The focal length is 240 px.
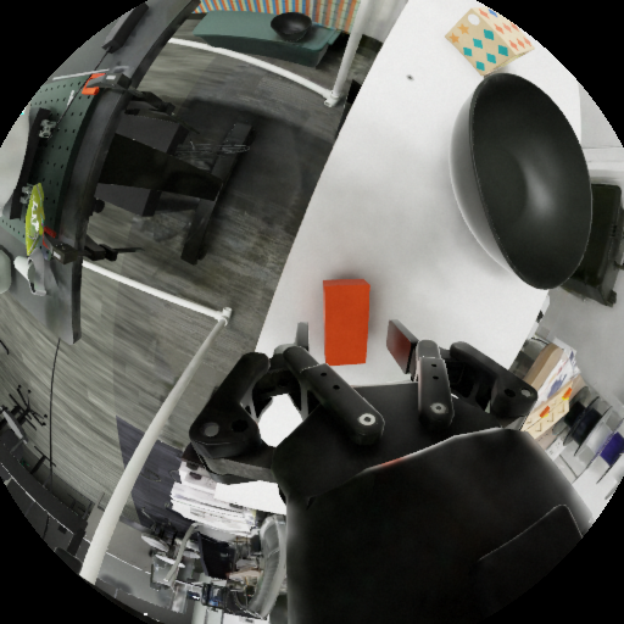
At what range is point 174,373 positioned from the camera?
47.43 inches

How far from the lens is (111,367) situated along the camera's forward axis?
3.915ft

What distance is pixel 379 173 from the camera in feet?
0.523

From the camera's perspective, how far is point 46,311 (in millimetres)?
240

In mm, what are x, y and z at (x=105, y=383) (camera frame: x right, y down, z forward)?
(-1477, 510, 1242)

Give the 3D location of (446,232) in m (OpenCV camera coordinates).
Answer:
(0.113, -0.067, 0.176)

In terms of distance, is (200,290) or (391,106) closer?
(391,106)

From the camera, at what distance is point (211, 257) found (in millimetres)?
996

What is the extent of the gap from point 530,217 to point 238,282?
1.036 meters

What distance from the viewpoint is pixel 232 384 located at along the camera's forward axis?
0.090 m

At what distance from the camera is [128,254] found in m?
0.961

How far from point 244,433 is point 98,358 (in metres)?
1.824

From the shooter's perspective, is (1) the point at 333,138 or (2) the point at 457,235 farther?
(1) the point at 333,138

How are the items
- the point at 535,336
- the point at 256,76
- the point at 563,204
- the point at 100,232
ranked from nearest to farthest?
the point at 563,204, the point at 256,76, the point at 535,336, the point at 100,232

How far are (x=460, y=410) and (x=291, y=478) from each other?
6.4 cm

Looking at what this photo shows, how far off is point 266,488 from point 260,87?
1331mm

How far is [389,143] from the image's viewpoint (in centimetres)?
15.0
